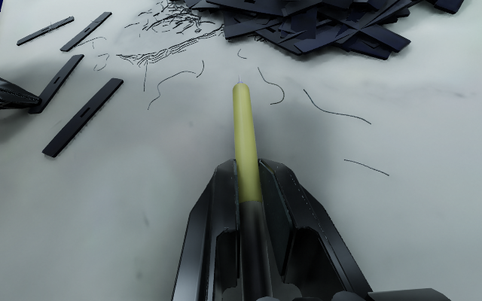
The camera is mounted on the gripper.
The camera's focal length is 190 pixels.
How far are the gripper fingertips from the black strip located at (94, 106)? 17.0 centimetres
